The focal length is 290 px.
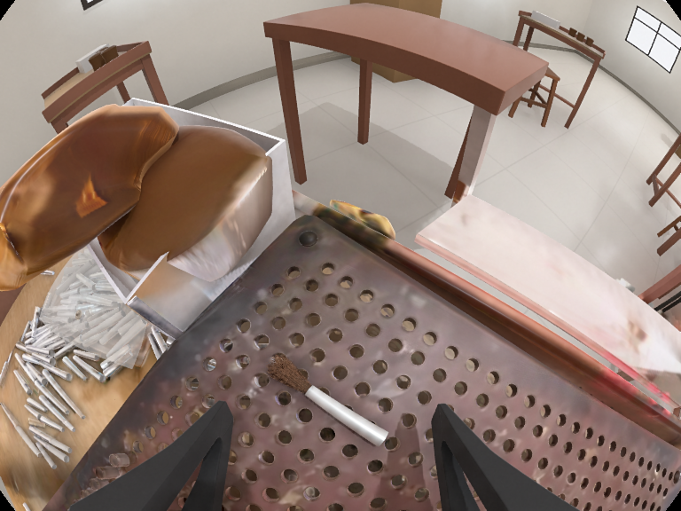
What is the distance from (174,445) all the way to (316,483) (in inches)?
2.81

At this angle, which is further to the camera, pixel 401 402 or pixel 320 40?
pixel 320 40

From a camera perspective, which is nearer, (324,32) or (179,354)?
(179,354)

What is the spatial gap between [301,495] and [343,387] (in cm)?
5.9

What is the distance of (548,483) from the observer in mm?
89

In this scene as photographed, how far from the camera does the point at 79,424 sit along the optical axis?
0.143m

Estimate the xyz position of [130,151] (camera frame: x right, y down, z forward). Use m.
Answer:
(-0.110, -0.055, 0.114)

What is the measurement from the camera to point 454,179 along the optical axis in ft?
4.072

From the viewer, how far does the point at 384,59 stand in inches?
22.10

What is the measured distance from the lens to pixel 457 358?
0.134 m

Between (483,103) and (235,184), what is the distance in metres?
0.551

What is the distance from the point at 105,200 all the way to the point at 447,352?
0.229 meters

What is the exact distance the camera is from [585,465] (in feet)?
0.289

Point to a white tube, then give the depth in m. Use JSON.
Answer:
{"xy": [346, 415], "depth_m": 0.114}

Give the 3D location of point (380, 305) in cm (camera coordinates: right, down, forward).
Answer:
(2.2, 2.7, 15.1)

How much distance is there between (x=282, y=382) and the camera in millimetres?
124

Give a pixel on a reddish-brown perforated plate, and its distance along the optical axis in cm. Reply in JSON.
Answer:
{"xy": [348, 261], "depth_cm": 16.5}

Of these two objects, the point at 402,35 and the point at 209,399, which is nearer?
the point at 209,399

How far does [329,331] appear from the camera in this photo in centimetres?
14.3
